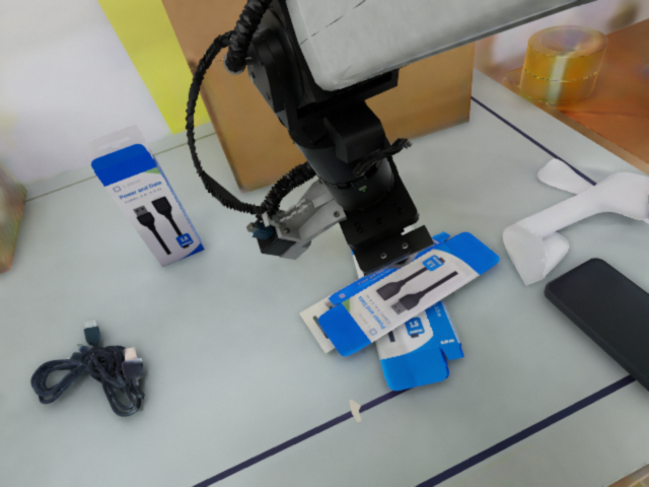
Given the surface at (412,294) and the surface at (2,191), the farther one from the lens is the surface at (2,191).
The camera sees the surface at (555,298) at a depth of 17.6 inches.
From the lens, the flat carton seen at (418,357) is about 17.1 inches away.
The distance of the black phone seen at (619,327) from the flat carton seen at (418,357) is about 7.7 inches.
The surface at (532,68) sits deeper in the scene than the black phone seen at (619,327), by 10.3 inches.
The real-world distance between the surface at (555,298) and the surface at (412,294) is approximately 5.8 inches.
